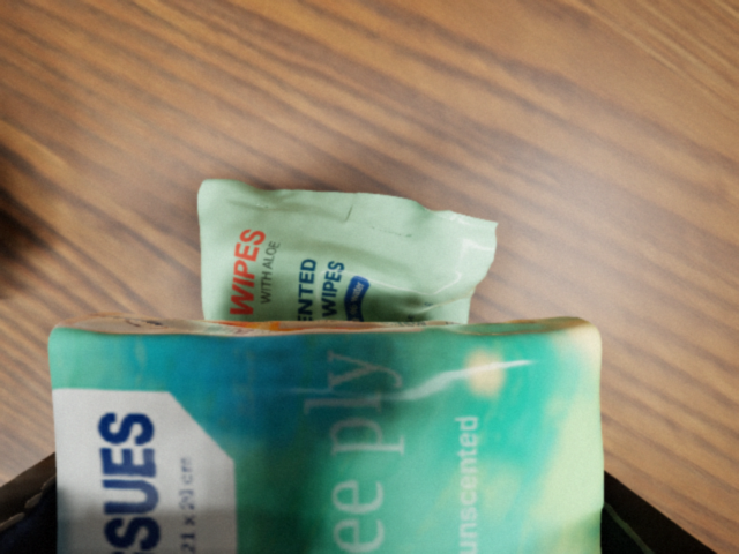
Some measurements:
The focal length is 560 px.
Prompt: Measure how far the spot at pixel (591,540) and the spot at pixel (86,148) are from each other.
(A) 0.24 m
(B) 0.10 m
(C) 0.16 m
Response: C

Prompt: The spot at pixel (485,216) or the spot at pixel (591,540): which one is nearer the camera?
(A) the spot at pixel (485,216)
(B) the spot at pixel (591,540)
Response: B

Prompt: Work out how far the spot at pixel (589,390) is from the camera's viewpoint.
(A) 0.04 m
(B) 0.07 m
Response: B

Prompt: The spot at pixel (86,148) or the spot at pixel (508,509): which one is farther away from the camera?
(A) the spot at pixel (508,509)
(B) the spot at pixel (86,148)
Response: B

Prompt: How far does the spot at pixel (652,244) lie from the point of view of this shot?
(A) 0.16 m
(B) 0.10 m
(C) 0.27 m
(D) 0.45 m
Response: A

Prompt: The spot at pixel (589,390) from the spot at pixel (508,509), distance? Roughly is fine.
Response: 0.02 m

